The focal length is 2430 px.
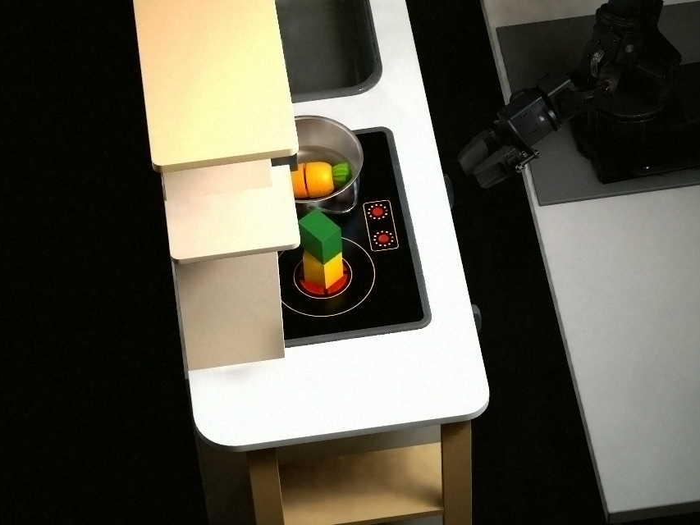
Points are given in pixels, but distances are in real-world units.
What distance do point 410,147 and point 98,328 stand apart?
2.345 ft

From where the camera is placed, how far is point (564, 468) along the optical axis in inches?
119.22

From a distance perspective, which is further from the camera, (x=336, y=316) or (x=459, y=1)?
(x=459, y=1)

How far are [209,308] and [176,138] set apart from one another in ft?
1.008

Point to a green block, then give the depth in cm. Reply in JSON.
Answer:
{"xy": [312, 227], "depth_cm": 246.3}

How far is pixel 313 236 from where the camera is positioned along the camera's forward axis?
2.460 m

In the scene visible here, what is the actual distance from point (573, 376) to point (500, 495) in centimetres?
44.5

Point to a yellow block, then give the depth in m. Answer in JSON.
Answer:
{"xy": [315, 275], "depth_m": 2.500}

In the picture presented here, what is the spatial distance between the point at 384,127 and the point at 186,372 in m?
0.373

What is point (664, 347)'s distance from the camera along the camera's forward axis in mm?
2604

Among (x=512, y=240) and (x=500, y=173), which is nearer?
(x=500, y=173)

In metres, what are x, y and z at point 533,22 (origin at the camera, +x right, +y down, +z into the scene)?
(0.219, -0.286, 2.904)

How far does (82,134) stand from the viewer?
11.171 ft

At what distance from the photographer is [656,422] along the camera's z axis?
254.4 cm

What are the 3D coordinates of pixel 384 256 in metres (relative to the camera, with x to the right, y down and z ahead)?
(0.036, -0.006, 2.535)

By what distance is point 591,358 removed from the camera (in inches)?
102.33

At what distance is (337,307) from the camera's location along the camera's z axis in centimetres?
249.6

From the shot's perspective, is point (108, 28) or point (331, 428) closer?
point (331, 428)

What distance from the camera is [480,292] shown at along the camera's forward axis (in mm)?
3207
